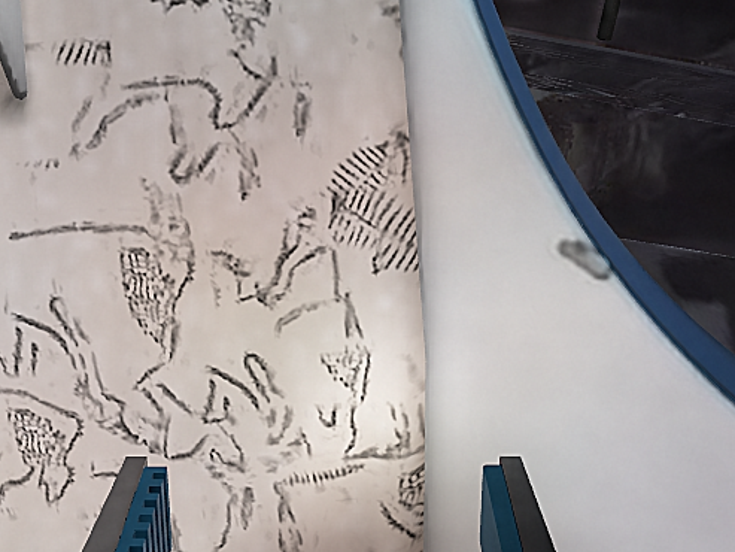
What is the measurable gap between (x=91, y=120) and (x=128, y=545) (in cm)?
12.3

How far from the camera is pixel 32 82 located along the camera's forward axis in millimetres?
250

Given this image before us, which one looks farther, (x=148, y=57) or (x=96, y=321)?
(x=96, y=321)

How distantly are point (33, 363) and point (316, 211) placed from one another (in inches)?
3.48

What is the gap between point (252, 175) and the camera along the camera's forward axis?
0.248 m

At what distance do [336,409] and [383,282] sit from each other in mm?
37

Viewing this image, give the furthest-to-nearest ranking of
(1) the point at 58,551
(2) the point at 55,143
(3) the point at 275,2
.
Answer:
(1) the point at 58,551
(2) the point at 55,143
(3) the point at 275,2

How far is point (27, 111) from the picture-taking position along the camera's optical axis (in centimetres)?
25.3

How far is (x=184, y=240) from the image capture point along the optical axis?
259 mm

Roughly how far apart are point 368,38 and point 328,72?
12 mm

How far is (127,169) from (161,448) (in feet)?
0.250

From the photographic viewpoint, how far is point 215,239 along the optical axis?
0.842 feet

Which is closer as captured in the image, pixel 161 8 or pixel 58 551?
pixel 161 8

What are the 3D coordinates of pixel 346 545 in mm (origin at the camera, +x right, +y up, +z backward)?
(-6, -71, -284)

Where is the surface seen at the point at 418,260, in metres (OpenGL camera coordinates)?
(0.012, 0.004, -0.257)

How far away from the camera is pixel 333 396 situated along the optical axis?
0.269 meters

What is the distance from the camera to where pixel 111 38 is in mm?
244

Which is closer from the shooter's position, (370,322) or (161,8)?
(161,8)

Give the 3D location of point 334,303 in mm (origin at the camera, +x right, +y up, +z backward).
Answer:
(-8, -7, -260)

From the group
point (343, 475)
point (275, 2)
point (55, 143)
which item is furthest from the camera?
point (343, 475)

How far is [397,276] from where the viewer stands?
0.837ft

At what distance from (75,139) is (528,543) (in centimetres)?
15.1

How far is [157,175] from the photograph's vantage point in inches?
10.00
